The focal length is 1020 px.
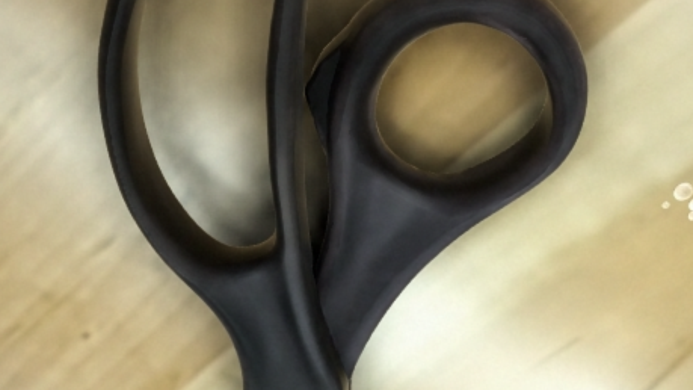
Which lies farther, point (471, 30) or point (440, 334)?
point (440, 334)

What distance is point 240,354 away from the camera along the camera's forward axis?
0.17 meters

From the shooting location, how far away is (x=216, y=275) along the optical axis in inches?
6.31

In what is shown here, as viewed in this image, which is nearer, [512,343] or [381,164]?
[381,164]

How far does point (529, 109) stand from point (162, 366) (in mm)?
80

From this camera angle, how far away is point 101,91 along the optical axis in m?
0.15

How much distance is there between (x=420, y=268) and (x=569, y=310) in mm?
32

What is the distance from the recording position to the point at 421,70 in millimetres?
162

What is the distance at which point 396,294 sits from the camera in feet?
0.54

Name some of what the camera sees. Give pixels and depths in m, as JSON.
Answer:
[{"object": "scissors", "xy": [390, 239], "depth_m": 0.162}]

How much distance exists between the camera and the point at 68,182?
0.17 metres

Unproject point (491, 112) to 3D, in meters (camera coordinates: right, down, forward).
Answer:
(0.023, -0.013, 0.164)

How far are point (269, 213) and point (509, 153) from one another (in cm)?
4.2

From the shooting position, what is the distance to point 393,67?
162 millimetres

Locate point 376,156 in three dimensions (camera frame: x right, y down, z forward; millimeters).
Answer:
(5, -6, 159)

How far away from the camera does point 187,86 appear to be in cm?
16.5
